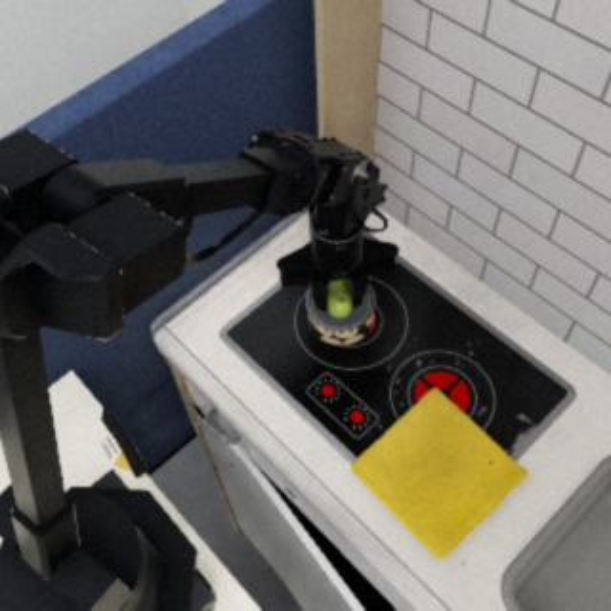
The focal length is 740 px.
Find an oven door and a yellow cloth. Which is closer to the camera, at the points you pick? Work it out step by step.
Oven door: pixel (243, 487), depth ≈ 89.2 cm
Yellow cloth: pixel (413, 472), depth ≈ 64.1 cm
Depths: 64.1 < 89.2
Answer: yellow cloth
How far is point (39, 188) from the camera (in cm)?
32.6
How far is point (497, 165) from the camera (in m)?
0.625
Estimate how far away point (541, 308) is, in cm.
70.2
